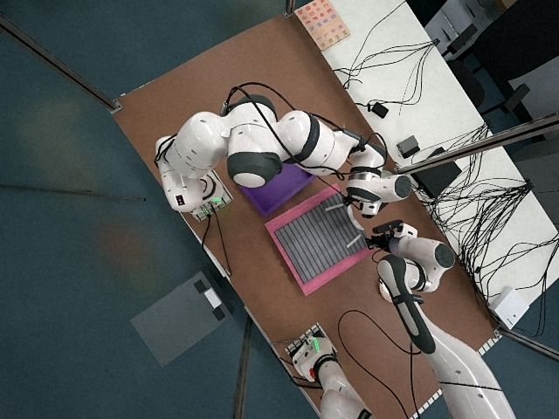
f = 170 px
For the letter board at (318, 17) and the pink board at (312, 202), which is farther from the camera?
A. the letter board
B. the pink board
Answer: A
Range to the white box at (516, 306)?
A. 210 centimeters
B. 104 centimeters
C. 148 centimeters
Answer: B
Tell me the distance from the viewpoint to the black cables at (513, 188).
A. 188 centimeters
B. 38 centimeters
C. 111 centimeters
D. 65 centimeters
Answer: C
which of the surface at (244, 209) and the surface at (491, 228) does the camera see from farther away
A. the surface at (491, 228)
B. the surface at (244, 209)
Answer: A
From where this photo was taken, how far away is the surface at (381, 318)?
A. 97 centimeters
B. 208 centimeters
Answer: A
